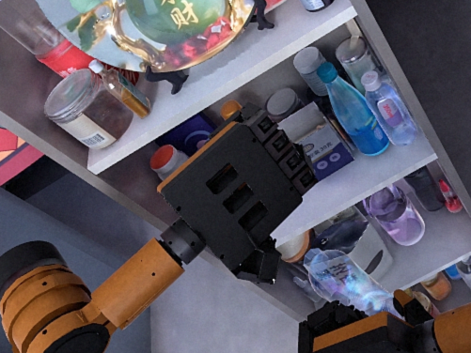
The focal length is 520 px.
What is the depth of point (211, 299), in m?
2.044
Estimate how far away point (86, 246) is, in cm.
200.9
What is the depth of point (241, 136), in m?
0.578
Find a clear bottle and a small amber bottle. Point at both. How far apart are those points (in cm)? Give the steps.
Clear bottle: pixel (404, 125), depth ~ 92.3 cm
Small amber bottle: pixel (136, 97), depth ~ 73.5 cm
Difference in the image plane ~ 41.6 cm
Depth difference = 92.3 - 73.5 = 18.8 cm
Total distance = sqrt(difference in the image plane**2 + depth difference**2) = sqrt(41.6**2 + 18.8**2) = 45.7 cm
